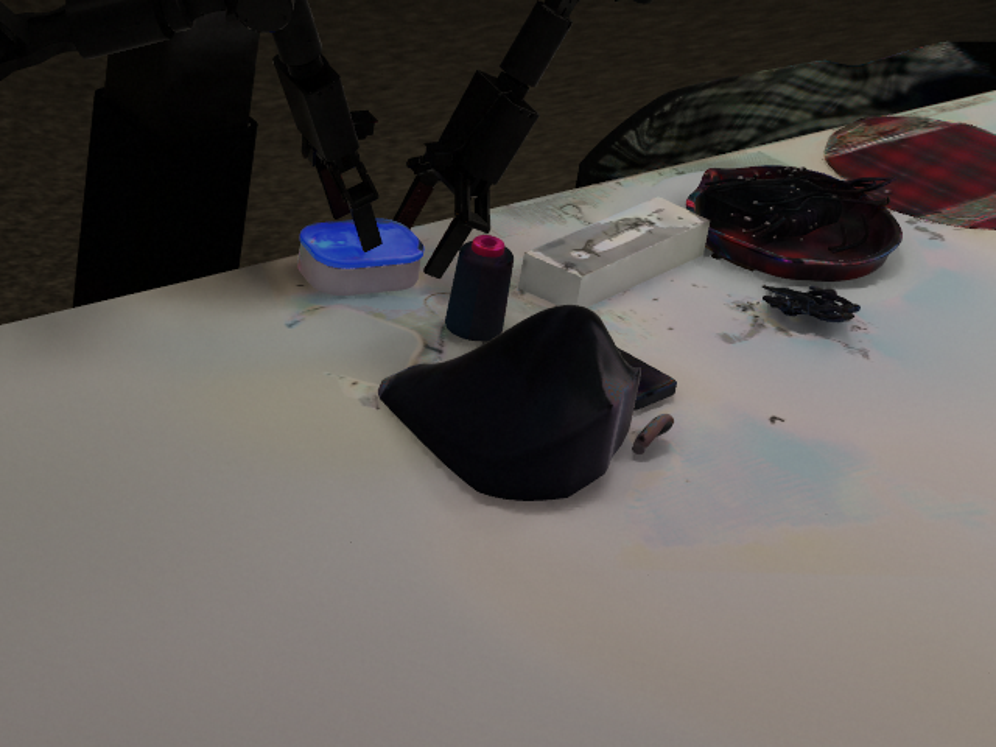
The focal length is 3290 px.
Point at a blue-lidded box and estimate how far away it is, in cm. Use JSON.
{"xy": [355, 284], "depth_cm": 363.2}
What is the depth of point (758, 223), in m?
3.923
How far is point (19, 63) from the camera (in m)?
3.449
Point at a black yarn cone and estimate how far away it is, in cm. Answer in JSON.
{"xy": [472, 274], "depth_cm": 355.7}
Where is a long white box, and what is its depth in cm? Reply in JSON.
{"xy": [581, 279], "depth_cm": 366.6}
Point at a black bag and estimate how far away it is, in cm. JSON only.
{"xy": [543, 386], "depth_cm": 336.4}
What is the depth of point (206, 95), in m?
4.011
